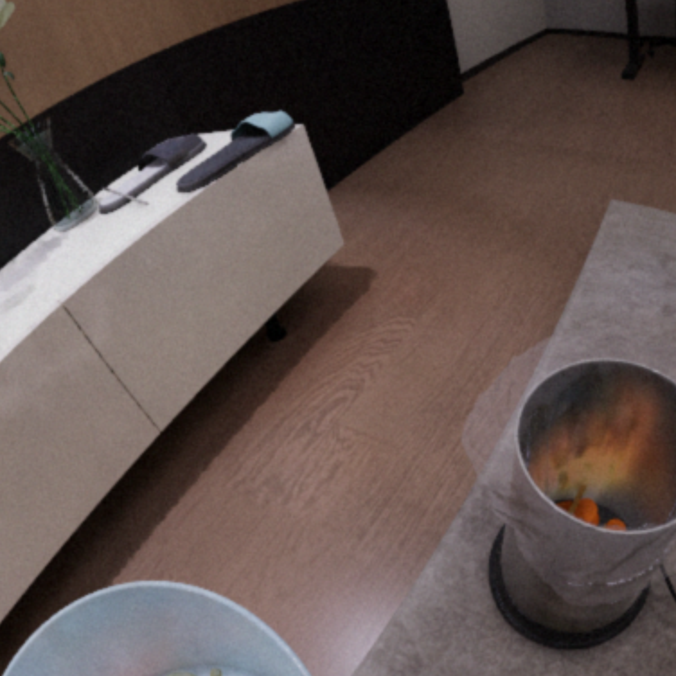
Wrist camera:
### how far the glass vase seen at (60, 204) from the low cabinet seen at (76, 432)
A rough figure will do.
Around 44 cm.

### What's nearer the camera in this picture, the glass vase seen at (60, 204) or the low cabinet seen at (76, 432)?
The low cabinet.

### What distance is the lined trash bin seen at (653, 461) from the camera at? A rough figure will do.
Around 45 cm.

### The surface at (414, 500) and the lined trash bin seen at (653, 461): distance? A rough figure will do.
Around 36 cm.

